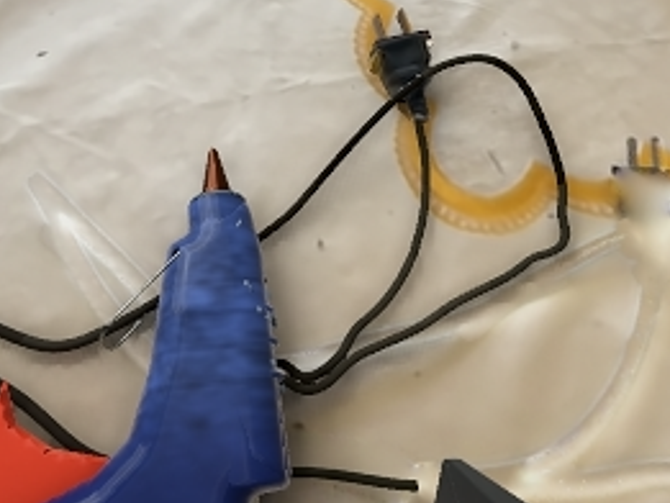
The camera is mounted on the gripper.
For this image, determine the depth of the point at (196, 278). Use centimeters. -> 20.2 cm
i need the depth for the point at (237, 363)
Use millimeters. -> 194 mm
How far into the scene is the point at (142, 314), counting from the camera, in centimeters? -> 22.1 cm
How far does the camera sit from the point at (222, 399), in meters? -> 0.189 m
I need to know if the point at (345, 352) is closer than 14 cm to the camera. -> no
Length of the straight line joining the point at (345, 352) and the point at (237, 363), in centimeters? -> 5.5 cm
